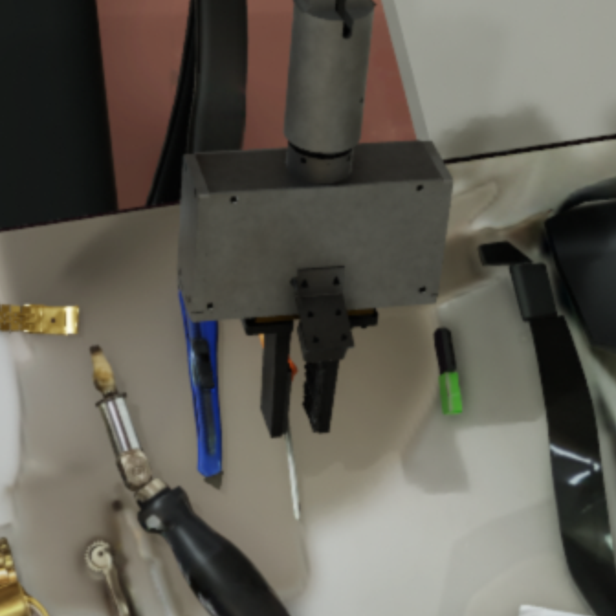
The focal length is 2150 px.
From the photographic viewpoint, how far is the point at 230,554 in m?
1.24

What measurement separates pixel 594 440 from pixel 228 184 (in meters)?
0.33

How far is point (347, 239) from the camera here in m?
1.18

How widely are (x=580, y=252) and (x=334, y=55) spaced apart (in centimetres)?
30.8

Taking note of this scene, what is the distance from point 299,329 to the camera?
1.19 meters

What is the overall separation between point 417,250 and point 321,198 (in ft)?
0.23

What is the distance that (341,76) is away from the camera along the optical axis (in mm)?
1118

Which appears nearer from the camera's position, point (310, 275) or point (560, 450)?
point (310, 275)

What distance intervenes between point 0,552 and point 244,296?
21.0cm

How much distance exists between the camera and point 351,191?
3.806 feet

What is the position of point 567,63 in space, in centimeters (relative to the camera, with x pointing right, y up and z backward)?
(17.1, 16.2, -141.3)

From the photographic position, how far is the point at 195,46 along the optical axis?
1.52 metres

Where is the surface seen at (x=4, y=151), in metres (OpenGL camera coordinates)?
(-0.230, 0.119, -1.634)

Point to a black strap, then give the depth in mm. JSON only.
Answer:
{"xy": [560, 391], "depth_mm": 1341}

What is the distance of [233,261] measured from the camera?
116.8cm

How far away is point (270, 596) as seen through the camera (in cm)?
124.0
